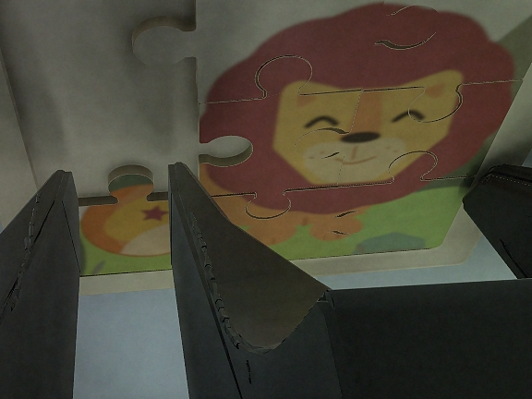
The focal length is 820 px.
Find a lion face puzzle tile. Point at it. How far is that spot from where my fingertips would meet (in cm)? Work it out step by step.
Where the fingertips would meet: pixel (116, 159), depth ≈ 14.5 cm
Lion face puzzle tile: pixel (380, 141), depth ≈ 15.9 cm
Ahead = object depth - fingertip depth = 15.9 - 14.5 = 1.4 cm
Right of the fingertips ≈ 5.0 cm
Down from the fingertips ≈ -0.4 cm
Distance = sqrt(ahead^2 + right^2 + down^2) = sqrt(1.4^2 + 5.0^2 + (-0.4)^2) = 5.2 cm
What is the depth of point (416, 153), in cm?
16.3
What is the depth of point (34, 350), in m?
0.103
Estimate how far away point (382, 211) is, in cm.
18.1
